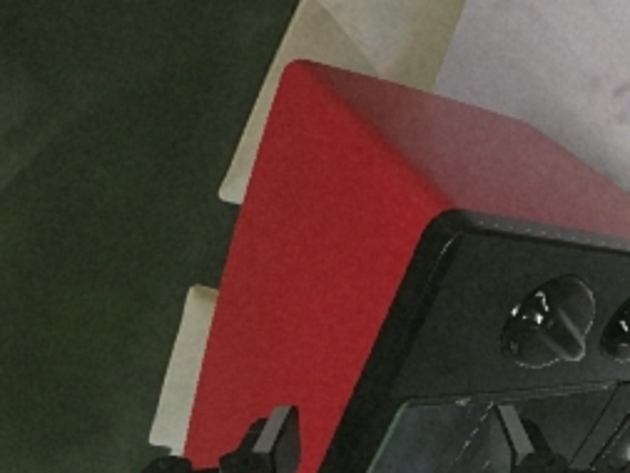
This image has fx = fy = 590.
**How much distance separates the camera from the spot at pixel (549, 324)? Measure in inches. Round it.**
~7 inches.

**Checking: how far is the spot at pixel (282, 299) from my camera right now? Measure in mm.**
~267 millimetres.

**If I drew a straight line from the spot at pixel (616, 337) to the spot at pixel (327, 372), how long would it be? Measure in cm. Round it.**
~11 centimetres.

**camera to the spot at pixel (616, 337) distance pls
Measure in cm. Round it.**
~21 centimetres.

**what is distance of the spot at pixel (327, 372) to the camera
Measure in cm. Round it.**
~22 centimetres.

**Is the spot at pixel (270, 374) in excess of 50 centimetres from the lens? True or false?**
False.

